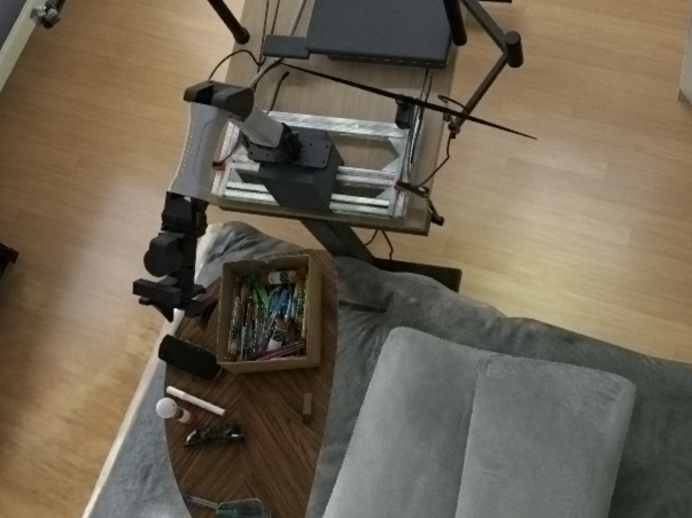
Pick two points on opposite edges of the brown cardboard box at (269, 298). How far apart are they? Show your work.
Real size ~ 24.3 cm
Edge pixels: (269, 258), (269, 370)
Apparent size = 370 - 258 = 112 px
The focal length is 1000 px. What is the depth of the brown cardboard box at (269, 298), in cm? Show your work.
Distance = focal length * real size / apparent size = 1000 * 24.3 / 112 = 217.0 cm
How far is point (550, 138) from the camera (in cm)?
328.0
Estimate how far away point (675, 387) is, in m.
2.533
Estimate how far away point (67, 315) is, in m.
3.434
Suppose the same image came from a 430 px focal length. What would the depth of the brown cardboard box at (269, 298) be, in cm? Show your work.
Distance = focal length * real size / apparent size = 430 * 24.3 / 112 = 93.3 cm
